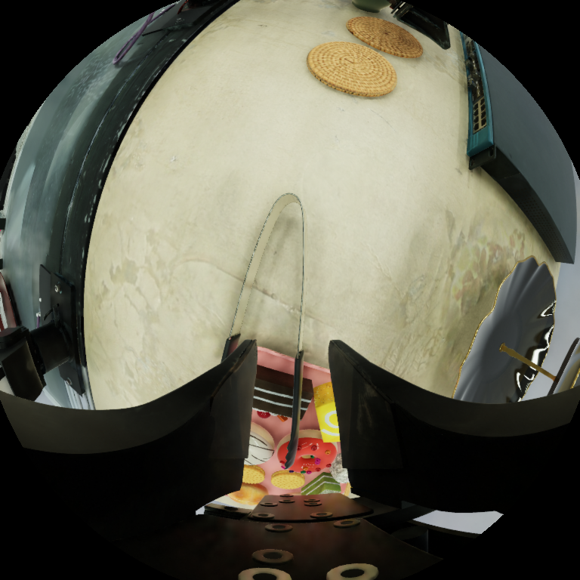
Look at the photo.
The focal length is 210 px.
Compare the depth of the brown woven coaster at <342, 60> and the yellow round biscuit at <289, 479>; which is closer to the camera?
=> the brown woven coaster
Compare the depth of the spot at pixel <139, 367> and the spot at pixel <436, 124>; which is closer to the camera?
=> the spot at pixel <436, 124>
Check whether the distance from the camera to the spot at pixel <319, 436> is below 0.1 m. Reply YES or NO.
=> NO
Say the depth of the spot at pixel <353, 237>. Report lengths in meters.
=> 0.169 m
What's the range from the camera to the spot at pixel <223, 347>? Report lengths in meters.
=> 0.189 m
distance the yellow round biscuit at <289, 479> and the brown woven coaster at <342, 60>
Report lengths in meters.
=> 0.509 m
Say whether the spot at pixel <102, 202> is located less than 0.4 m from the camera that shot this. Reply YES or NO.
=> YES
what is distance of the spot at pixel <60, 233> to the camera
Report lengths in meters.
=> 0.167 m
